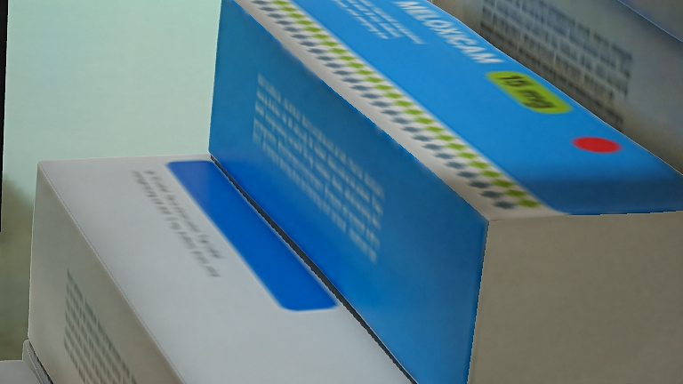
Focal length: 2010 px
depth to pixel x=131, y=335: 36.0 centimetres
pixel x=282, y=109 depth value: 39.4 centimetres
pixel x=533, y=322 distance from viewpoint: 32.4 centimetres
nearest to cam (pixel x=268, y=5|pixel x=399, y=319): pixel x=399, y=319
